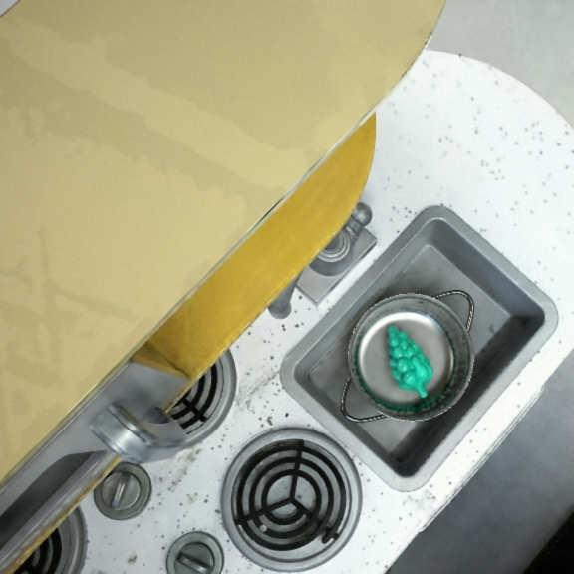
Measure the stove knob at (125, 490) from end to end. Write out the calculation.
Physical size ≈ 3.7 cm
Opposite edges: (100, 490), (141, 490)
Size in the image = 141 − 100 = 41 px
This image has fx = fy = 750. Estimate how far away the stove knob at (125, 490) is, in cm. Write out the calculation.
Depth = focal length × physical size / size in the image = 750 × 3.7 / 41 = 67.7 cm
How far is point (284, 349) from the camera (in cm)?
74.9
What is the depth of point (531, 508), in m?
1.302
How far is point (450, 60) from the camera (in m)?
0.818
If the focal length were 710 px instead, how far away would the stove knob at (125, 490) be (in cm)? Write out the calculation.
Depth = focal length × physical size / size in the image = 710 × 3.7 / 41 = 64.1 cm
